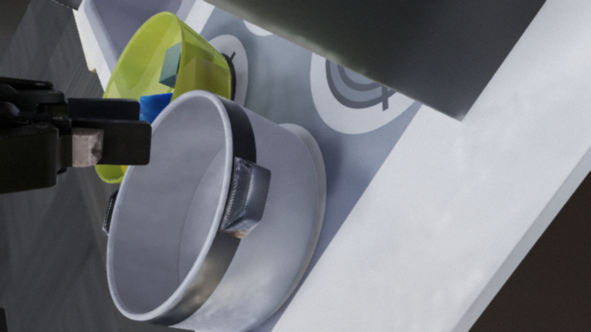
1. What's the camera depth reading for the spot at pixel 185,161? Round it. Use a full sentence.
The z-distance from the camera to the spot at pixel 185,161 is 0.50 m.
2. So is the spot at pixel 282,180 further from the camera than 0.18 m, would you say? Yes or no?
yes
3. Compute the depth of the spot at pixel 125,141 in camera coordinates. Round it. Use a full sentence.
From the look of it, the spot at pixel 125,141 is 0.41 m from the camera.
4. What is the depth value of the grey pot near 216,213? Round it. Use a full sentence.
The distance from the camera to the grey pot near 216,213 comes out to 0.38 m.
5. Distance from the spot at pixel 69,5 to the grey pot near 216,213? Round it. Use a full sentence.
Between the grey pot near 216,213 and the spot at pixel 69,5, the distance is 0.58 m.
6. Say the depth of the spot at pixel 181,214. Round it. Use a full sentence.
The range from the camera to the spot at pixel 181,214 is 0.51 m.
